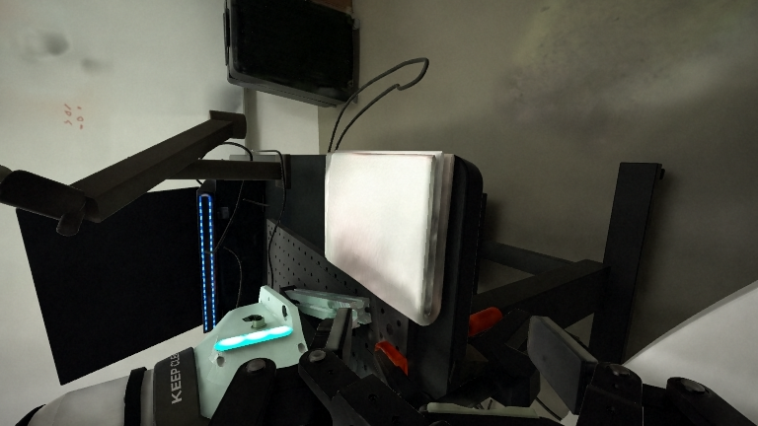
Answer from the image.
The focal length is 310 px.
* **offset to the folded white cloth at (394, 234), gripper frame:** 0.019 m to the left, 0.025 m up and 0.089 m forward.
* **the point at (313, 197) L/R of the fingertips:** Left.
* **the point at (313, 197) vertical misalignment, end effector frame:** 0.033 m up.
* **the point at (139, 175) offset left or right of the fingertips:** 0.218 m to the left.
